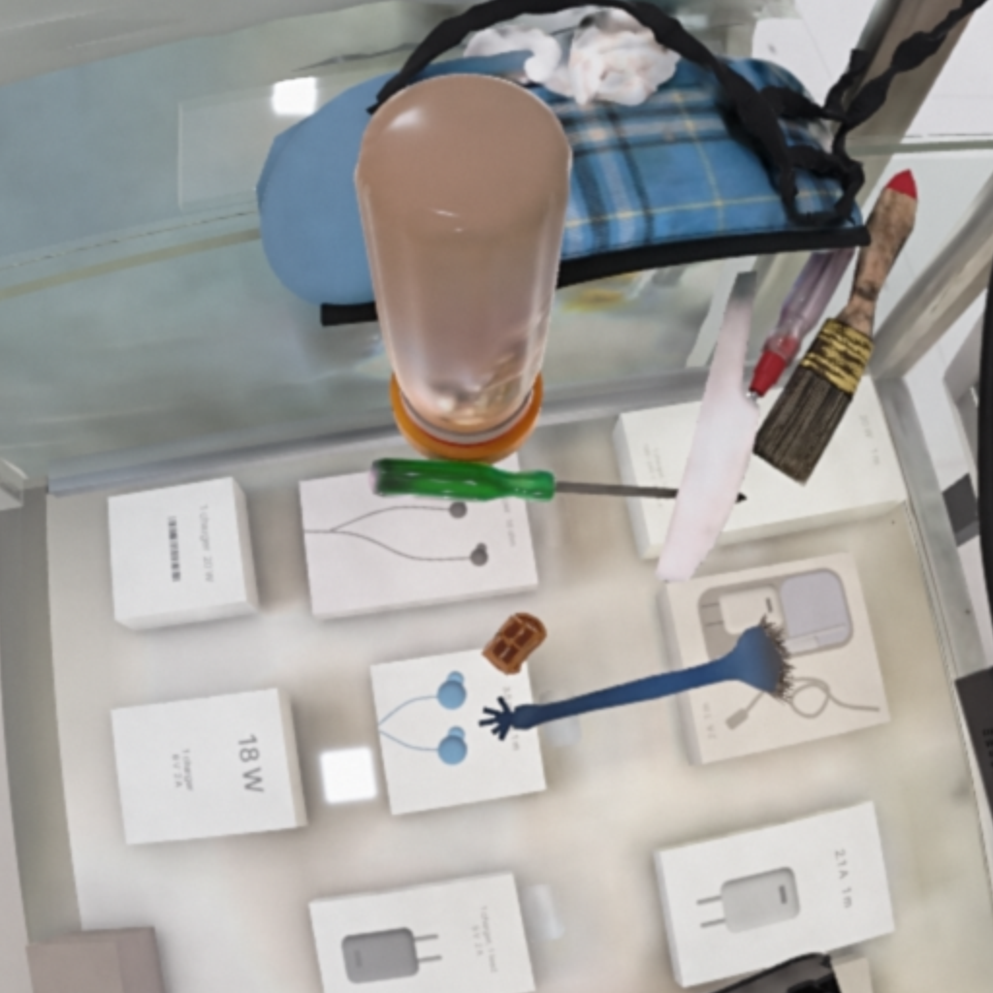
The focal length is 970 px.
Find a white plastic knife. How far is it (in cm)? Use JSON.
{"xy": [726, 458], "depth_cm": 33.1}
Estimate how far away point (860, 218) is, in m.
0.337
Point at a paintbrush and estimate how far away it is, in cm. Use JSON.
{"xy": [850, 352], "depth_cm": 34.5}
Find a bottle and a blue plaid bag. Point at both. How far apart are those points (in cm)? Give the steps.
Bottle: pixel (481, 243), depth ≈ 20.6 cm
Blue plaid bag: pixel (670, 198), depth ≈ 32.2 cm
Difference in the image plane ≈ 8.0 cm
Depth difference = 32.2 - 20.6 = 11.6 cm
Distance = sqrt(difference in the image plane^2 + depth difference^2) = sqrt(8.0^2 + 11.6^2) = 14.1 cm
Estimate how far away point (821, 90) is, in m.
1.323
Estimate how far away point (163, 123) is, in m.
0.461
